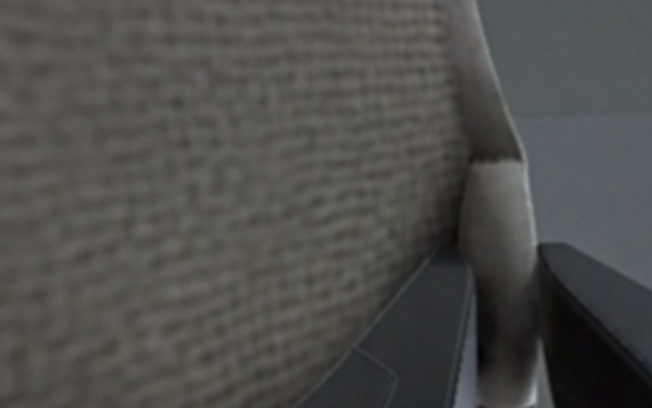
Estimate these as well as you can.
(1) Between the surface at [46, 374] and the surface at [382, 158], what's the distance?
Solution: 0.046 meters or so.
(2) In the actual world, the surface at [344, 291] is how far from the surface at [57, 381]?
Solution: They're about 0.035 meters apart.
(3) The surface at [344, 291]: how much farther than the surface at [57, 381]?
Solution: Roughly 0.025 meters farther from the camera.
